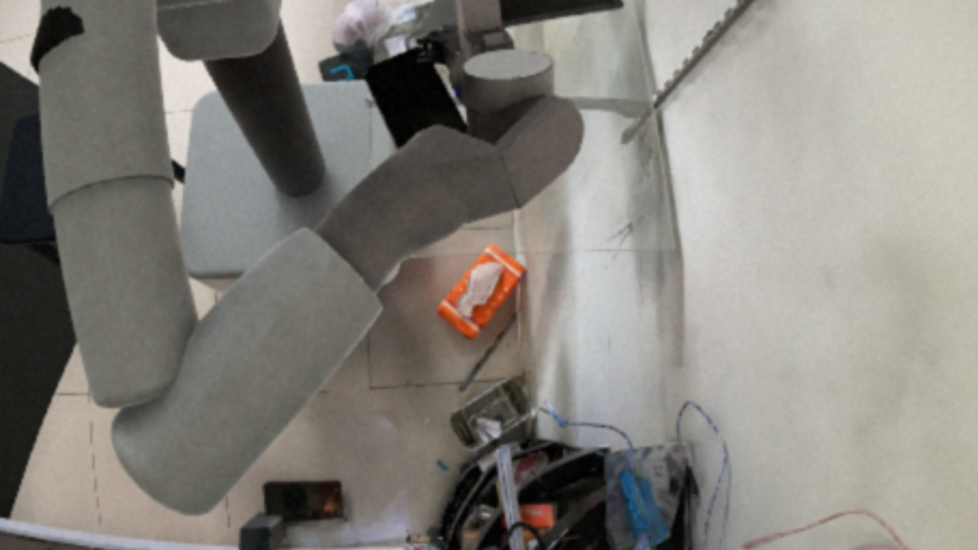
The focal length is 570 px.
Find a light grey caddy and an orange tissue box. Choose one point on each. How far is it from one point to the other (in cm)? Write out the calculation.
Light grey caddy: at (508, 411), depth ≈ 144.1 cm
Orange tissue box: at (486, 293), depth ≈ 140.3 cm
Difference across the image ≈ 30.9 cm
Depth difference = 144.1 - 140.3 = 3.8 cm
Straight-line distance = √(difference across the image² + depth difference²) = √(30.9² + 3.8²) = 31.1 cm
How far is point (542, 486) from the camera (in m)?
0.897
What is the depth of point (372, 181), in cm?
35.4
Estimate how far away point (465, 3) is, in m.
0.430
